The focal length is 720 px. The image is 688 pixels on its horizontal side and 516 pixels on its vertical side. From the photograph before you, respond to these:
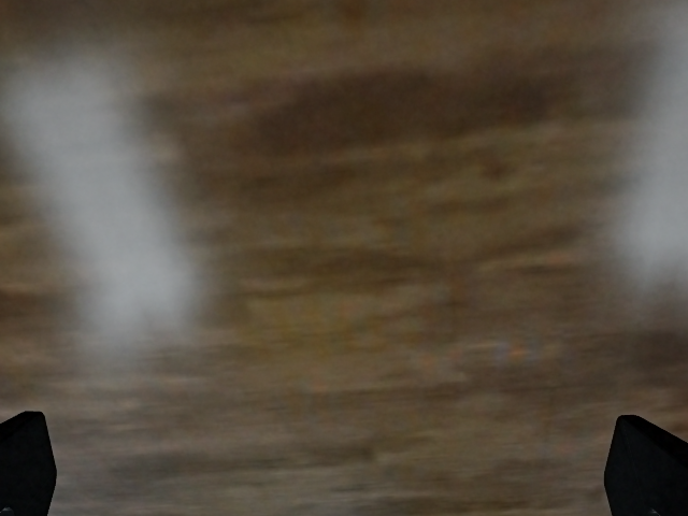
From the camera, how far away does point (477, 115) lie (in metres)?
0.55

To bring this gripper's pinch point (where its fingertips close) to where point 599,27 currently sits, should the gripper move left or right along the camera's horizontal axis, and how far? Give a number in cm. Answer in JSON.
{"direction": "right", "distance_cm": 17.8}

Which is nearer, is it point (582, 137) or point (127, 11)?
point (127, 11)

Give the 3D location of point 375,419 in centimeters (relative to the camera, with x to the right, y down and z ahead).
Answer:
(3.8, 19.4, 86.2)

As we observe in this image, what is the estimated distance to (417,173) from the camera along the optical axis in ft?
1.93

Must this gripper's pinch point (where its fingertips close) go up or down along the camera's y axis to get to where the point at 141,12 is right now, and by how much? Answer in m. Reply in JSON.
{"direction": "up", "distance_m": 0.196}

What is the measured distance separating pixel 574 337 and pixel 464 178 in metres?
0.25

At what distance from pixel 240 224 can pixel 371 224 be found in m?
0.12

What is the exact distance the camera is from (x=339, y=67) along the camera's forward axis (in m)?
0.52

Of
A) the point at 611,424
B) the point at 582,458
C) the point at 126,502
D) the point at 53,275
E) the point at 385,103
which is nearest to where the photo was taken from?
the point at 385,103

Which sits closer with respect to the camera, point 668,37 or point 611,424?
point 668,37

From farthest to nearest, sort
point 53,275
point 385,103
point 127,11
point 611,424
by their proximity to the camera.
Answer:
point 611,424
point 53,275
point 385,103
point 127,11

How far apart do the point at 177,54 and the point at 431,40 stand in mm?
179

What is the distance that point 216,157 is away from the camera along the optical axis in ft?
1.89

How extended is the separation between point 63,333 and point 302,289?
0.26 meters

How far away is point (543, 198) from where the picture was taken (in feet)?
2.00

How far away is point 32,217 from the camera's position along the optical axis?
2.042 ft

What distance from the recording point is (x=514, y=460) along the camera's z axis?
3.068 ft

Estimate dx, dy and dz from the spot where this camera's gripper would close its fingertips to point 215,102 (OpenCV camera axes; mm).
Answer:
(-94, -146, 423)

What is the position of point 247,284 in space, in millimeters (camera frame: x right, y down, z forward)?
(-92, 25, 686)

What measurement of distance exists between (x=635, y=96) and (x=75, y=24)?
405mm

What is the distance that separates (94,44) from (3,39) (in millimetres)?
62

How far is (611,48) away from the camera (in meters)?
0.51

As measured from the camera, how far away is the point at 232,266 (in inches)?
26.28

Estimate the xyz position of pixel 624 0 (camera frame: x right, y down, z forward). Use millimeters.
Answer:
(188, -172, 482)

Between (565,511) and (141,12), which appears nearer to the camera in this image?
(141,12)

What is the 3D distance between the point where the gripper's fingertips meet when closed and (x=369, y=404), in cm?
73.7
